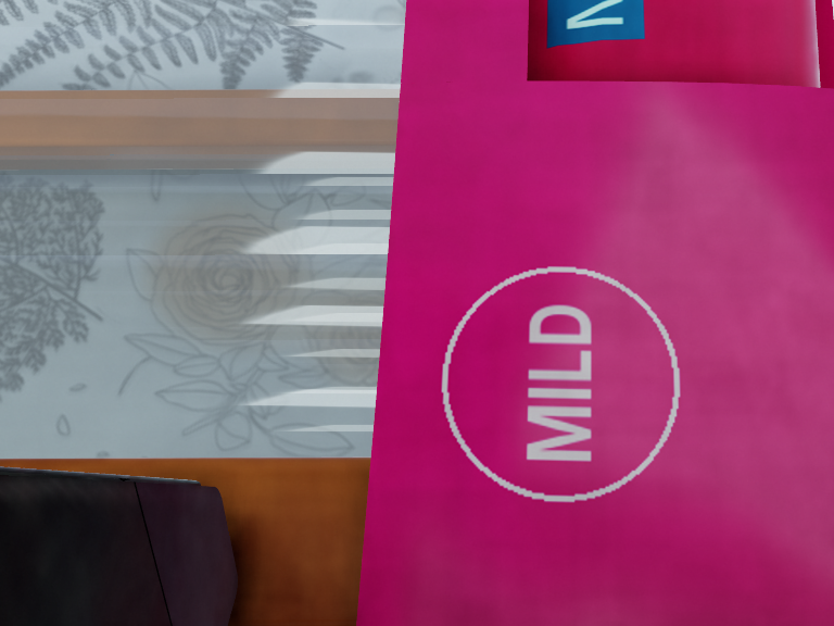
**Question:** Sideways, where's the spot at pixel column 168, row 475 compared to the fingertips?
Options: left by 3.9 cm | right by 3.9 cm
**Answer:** left by 3.9 cm

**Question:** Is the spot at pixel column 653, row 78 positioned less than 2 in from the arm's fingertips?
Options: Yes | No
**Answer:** Yes

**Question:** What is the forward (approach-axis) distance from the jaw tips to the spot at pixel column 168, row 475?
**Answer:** 0.8 cm.

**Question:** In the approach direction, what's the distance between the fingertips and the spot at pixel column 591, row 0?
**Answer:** 1.5 cm.

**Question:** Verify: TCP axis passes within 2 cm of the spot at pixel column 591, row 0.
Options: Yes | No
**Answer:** No

